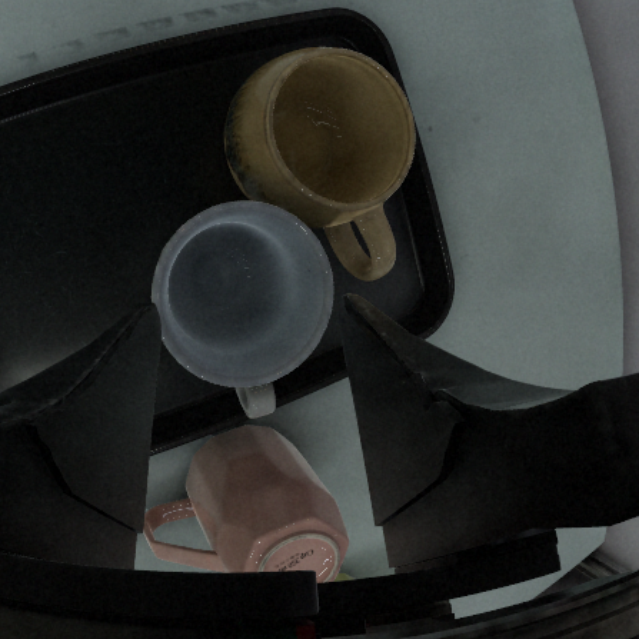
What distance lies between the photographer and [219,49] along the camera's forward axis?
28.0 cm

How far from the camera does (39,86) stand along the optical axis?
0.23 meters

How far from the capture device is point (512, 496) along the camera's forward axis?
58mm

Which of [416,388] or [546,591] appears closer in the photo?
[416,388]

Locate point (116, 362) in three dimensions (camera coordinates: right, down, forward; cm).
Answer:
(-4.4, 1.0, 10.4)

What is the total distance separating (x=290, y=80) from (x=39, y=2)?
17.4cm

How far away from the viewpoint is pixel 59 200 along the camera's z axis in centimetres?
26.7

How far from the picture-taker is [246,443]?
0.32 m

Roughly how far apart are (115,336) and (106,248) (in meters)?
0.20

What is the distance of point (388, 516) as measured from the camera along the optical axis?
0.11m

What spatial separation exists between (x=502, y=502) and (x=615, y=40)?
0.55m

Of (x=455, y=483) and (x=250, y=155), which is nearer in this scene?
(x=455, y=483)

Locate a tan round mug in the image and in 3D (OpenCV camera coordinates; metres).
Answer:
(346, 105), at (0.020, -0.137, 0.306)

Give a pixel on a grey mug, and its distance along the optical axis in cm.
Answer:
[243, 279], 29.9 cm

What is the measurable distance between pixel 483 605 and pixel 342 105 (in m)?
0.55

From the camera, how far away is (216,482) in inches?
11.50

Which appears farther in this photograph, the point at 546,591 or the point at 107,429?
the point at 546,591

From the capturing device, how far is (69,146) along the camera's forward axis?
0.863ft

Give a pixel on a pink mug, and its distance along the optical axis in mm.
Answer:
(273, 503), 261 mm

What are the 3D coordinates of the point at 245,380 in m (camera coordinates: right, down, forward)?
(-0.034, 0.029, 0.235)
